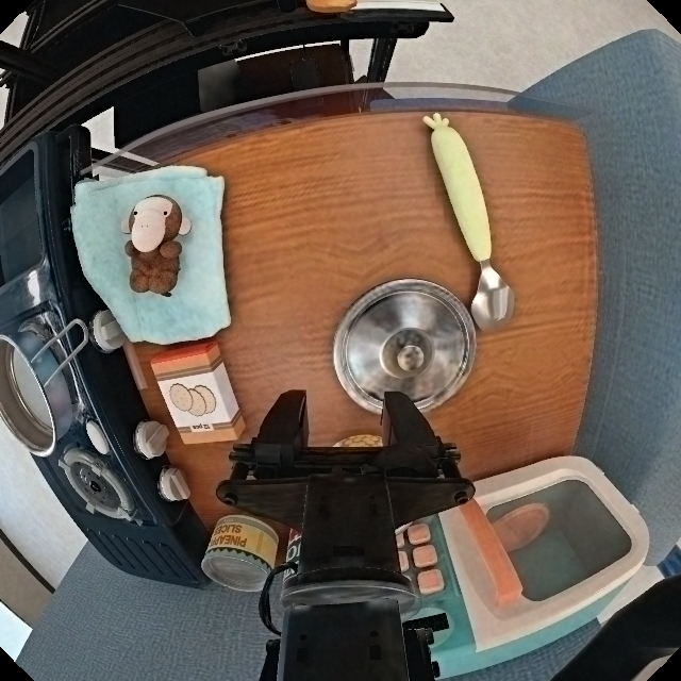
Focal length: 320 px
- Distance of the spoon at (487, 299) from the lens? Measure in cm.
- approximately 18.8 centimetres
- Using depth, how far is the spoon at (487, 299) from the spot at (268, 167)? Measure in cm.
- approximately 16.4 centimetres
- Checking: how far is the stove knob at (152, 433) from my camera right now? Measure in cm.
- approximately 21.4 centimetres
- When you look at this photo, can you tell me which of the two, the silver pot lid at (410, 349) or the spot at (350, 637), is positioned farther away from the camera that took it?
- the silver pot lid at (410, 349)
